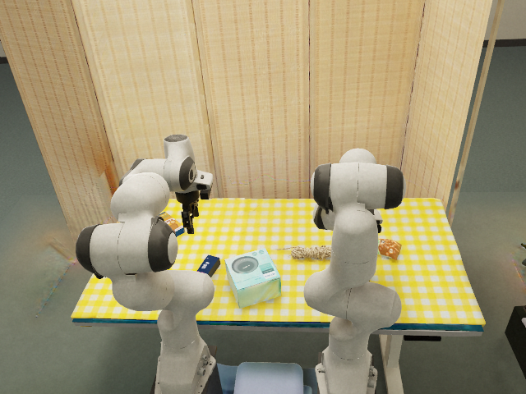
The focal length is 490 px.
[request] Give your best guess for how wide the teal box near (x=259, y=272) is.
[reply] ~0.6 feet
